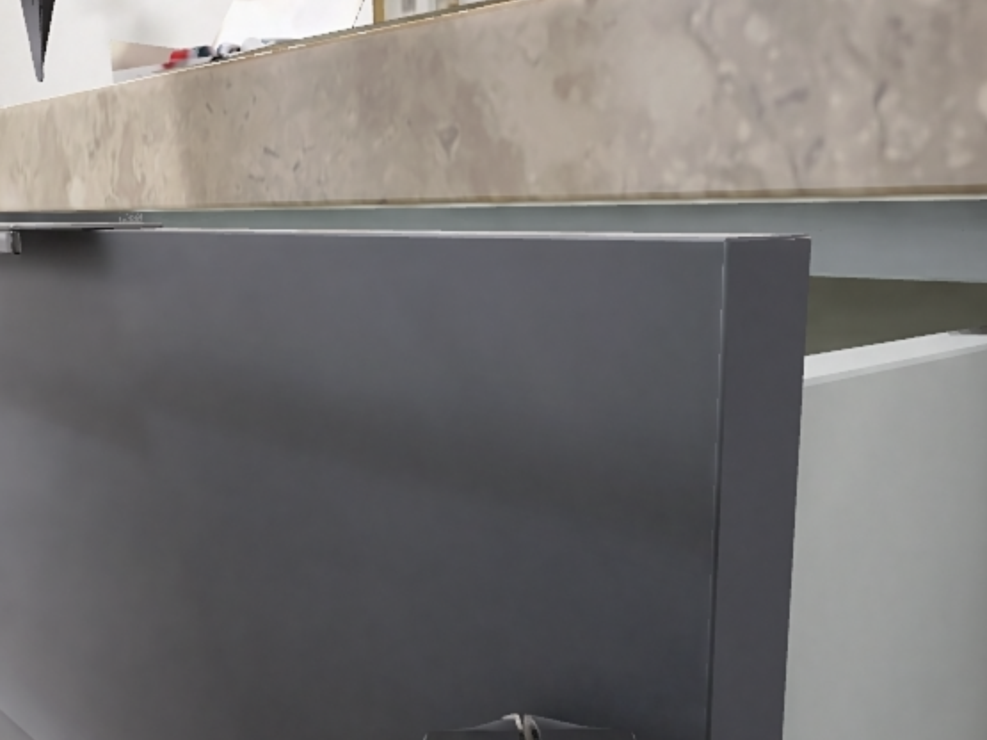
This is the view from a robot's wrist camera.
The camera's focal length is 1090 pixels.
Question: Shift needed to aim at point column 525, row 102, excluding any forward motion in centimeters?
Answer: right by 0.5 centimeters, up by 13.5 centimeters

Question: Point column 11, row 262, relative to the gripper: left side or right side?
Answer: left

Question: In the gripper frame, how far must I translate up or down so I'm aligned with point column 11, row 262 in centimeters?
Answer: up by 8.7 centimeters

